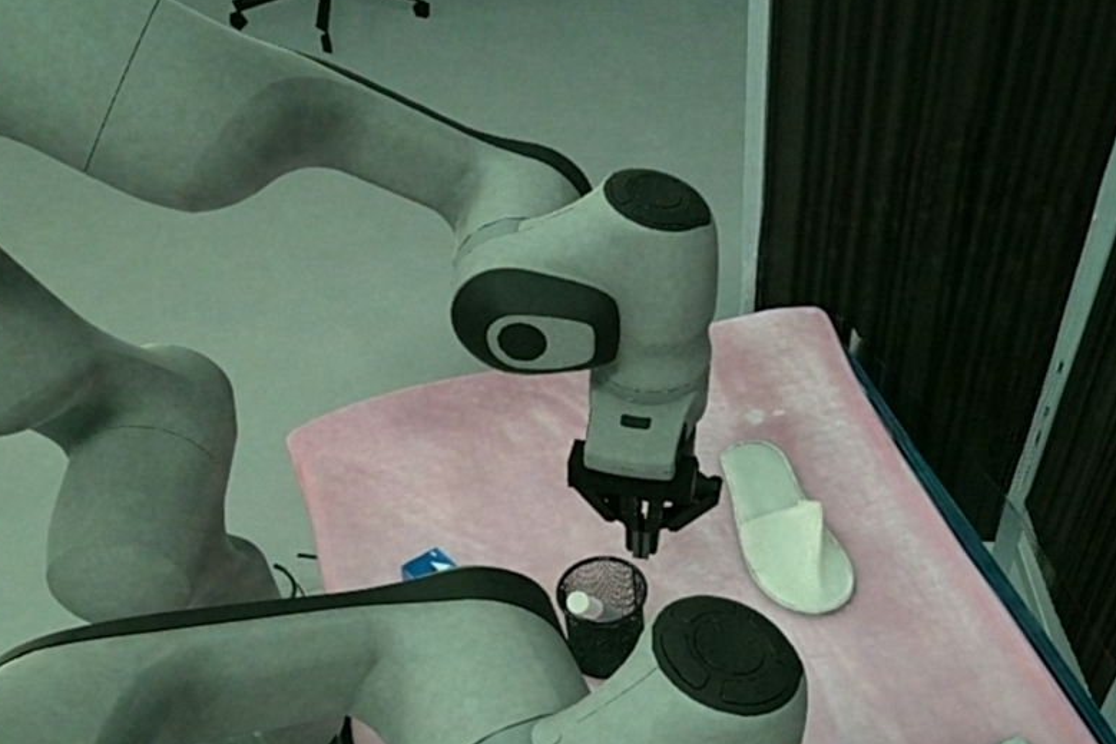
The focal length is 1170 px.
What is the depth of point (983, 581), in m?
1.283
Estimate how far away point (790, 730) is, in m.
0.506
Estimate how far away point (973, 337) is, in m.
1.808
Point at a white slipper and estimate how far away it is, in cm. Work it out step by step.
Position in the image: (777, 565)
Edges: (742, 547), (820, 508)
Size in the image = sqrt((820 - 742)^2 + (547 - 508)^2) = 87 px
Physical size: about 9.8 cm
Depth = focal length * physical size / size in the image = 1170 * 9.8 / 87 = 131.8 cm
